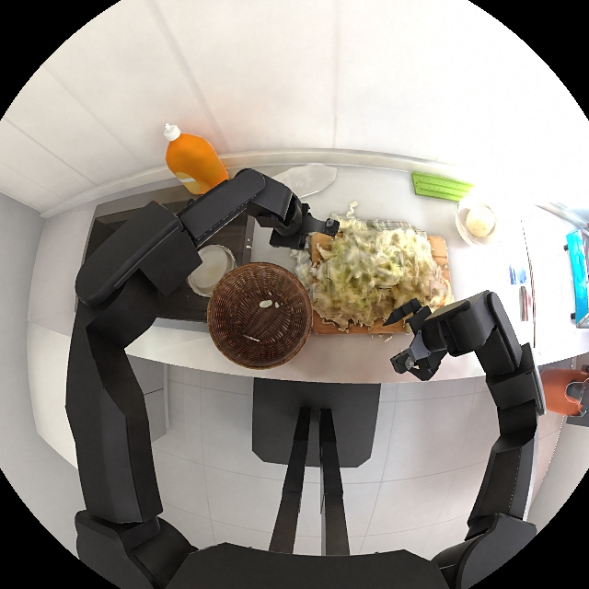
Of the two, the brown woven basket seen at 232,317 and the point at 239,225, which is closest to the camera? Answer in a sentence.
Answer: That's the brown woven basket seen at 232,317.
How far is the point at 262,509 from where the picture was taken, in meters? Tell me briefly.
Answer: Close to 1.159 m.
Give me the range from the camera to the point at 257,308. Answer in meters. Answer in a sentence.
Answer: I'd estimate 0.550 m.
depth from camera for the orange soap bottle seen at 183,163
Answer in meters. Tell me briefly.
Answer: Somewhere near 0.468 m.
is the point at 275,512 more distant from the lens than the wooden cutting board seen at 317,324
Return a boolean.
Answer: True
